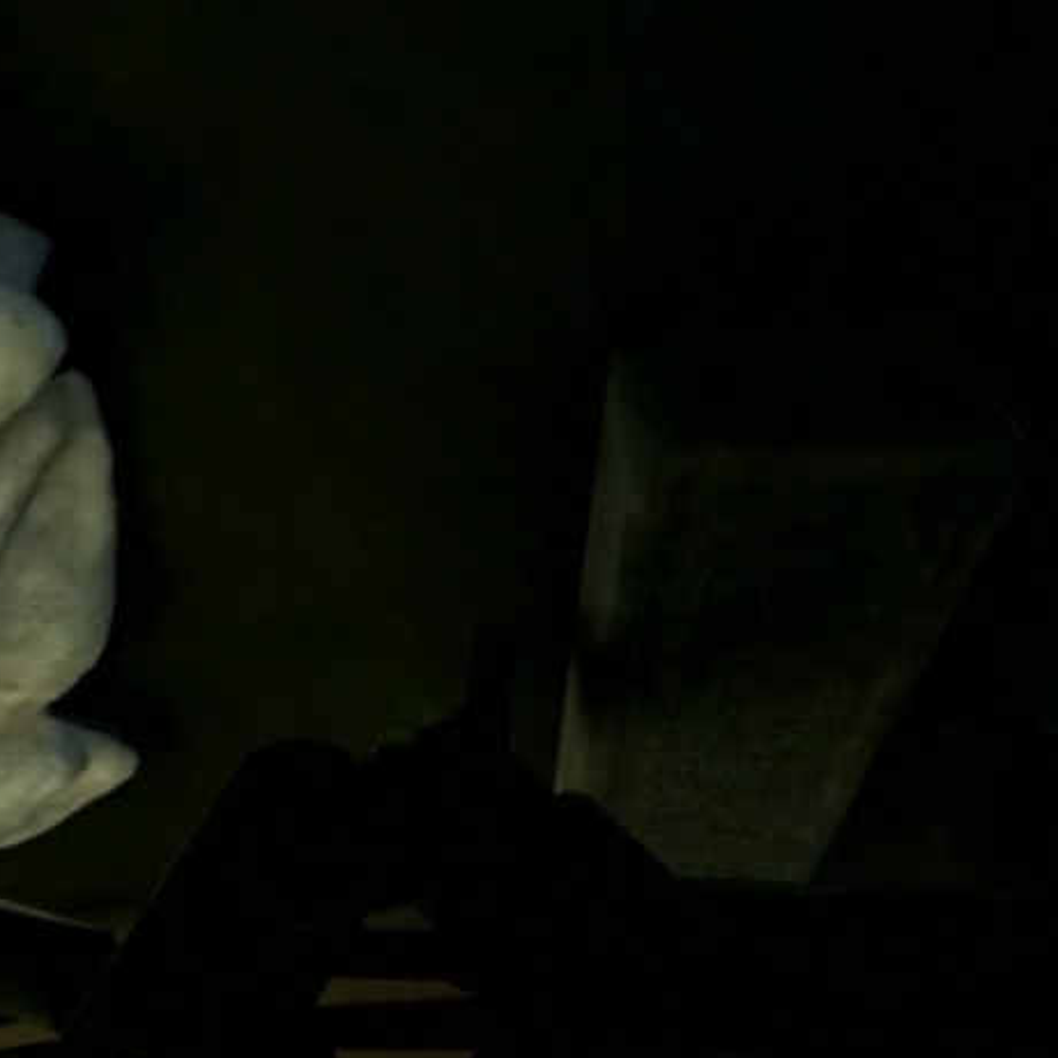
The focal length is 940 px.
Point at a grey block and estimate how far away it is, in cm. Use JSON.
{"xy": [778, 557], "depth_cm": 12.8}
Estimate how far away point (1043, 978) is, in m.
0.08
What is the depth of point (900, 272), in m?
0.13
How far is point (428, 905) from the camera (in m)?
0.12
